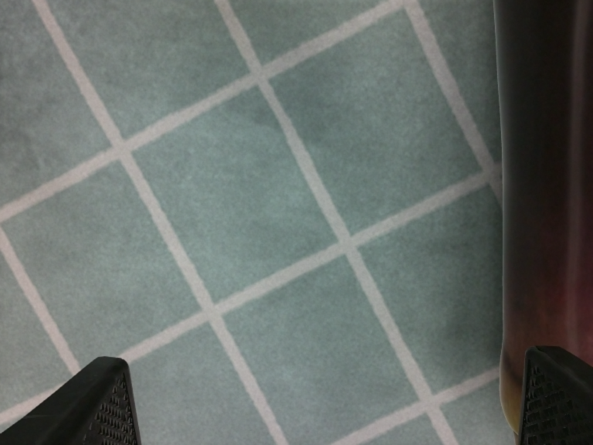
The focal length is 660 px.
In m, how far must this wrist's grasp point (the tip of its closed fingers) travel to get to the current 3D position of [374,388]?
0.058

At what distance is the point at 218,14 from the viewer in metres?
0.161

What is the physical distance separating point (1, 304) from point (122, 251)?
36mm

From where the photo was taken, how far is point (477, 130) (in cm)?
16.3

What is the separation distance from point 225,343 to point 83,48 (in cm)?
8.3

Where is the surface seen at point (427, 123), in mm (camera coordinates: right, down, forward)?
(32, -25, 163)

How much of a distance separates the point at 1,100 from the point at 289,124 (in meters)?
0.073

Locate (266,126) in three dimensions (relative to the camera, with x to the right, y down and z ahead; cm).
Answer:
(-0.7, -2.4, 16.4)

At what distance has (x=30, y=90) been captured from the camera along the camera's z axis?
0.541 ft

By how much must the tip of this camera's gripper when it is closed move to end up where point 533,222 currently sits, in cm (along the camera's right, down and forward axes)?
(4.5, -3.1, 2.3)

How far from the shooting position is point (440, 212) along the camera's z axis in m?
0.165

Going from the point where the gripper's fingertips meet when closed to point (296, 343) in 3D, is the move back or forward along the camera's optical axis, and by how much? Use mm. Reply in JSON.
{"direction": "forward", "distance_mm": 54}

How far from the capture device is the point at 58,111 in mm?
165

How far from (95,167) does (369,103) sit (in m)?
0.071

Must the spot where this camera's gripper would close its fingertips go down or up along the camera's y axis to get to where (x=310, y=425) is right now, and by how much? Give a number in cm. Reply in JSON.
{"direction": "down", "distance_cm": 2.3}

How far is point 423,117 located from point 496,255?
3.9cm

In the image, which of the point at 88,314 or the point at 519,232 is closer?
the point at 519,232

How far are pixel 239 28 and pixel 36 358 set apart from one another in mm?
102

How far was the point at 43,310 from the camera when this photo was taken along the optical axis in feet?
0.569

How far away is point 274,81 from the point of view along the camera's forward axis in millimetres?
162

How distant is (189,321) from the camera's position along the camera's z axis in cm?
17.3

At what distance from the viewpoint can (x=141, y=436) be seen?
0.178 m

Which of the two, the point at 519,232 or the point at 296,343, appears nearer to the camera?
the point at 519,232

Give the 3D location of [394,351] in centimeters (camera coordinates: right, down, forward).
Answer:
(2.6, 3.4, 17.1)
